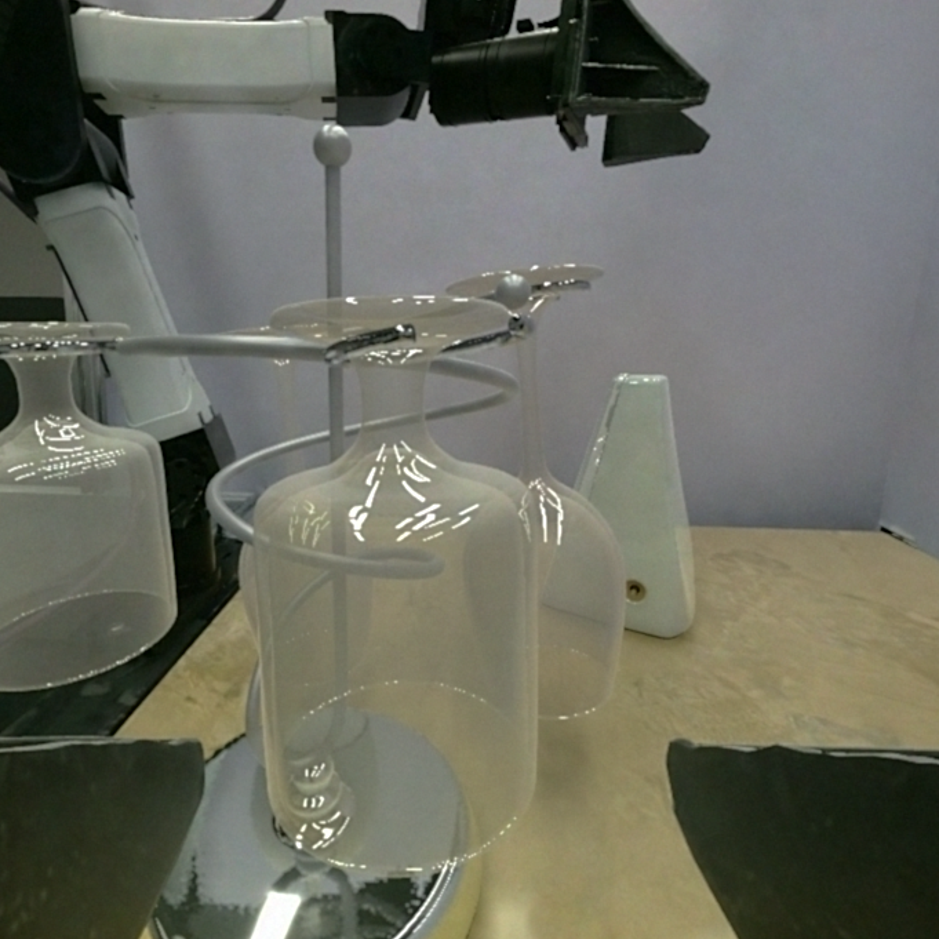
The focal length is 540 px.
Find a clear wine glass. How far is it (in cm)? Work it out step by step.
Pixel: (386, 732)
Edge pixels: (395, 295), (395, 876)
Size in pixels = 876 − 295 = 581 px
Actual size ≈ 11.3 cm
Depth = focal length × actual size / size in pixels = 540 × 11.3 / 581 = 10.5 cm
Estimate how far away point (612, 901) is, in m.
0.229
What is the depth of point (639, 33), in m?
0.342
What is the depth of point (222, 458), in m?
0.455
